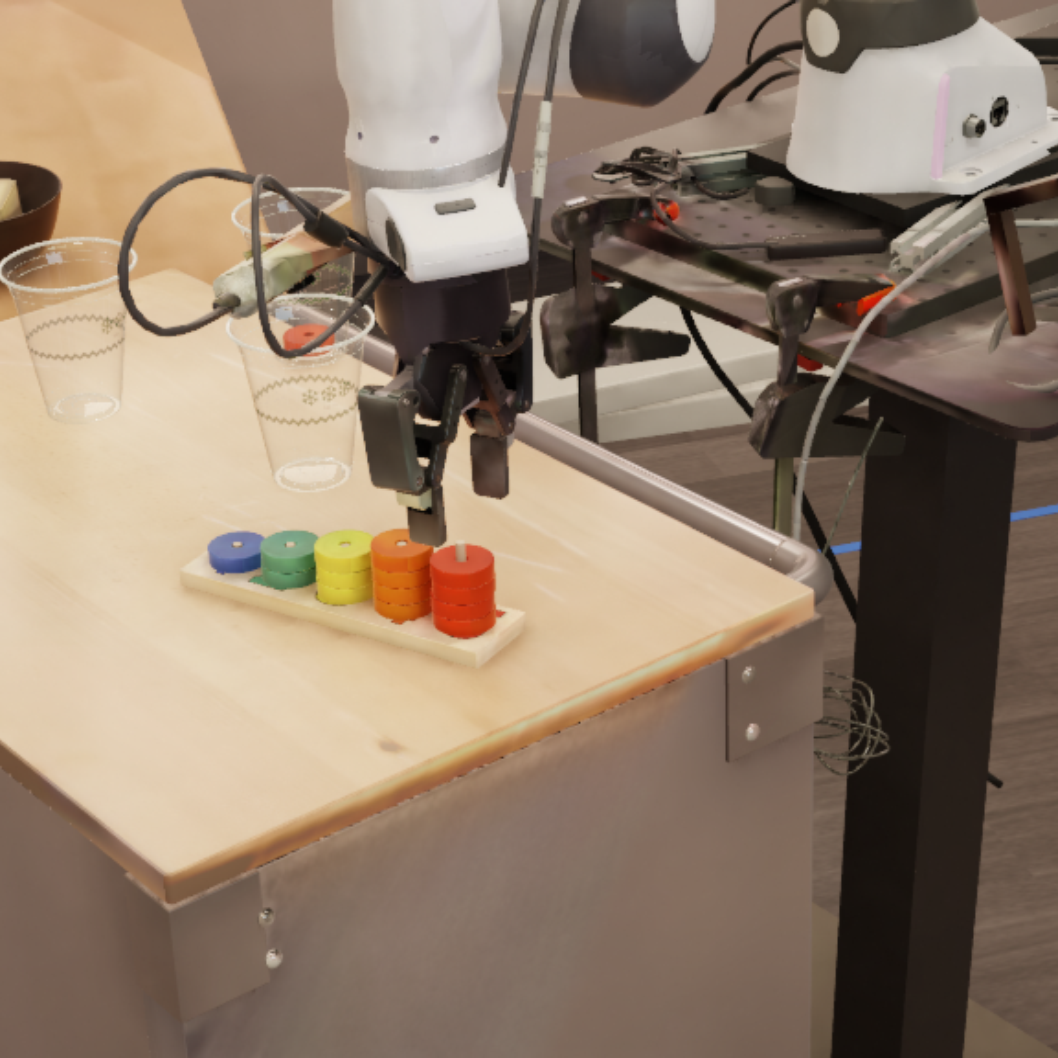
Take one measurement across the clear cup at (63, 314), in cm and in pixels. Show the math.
Actual span ≈ 12.9 cm
Endpoints: (57, 239), (72, 423)
Apparent span = √((72 − 57)² + (423 − 239)²) = 185 px
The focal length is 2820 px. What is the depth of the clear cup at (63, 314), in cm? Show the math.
Distance from the camera = focal length × actual span / apparent span = 2820 × 12.9 / 185 = 196.6 cm
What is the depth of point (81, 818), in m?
1.50
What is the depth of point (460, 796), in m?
1.54
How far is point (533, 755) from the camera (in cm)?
156.2
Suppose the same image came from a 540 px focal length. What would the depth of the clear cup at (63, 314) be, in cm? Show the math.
Distance from the camera = focal length × actual span / apparent span = 540 × 12.9 / 185 = 37.7 cm
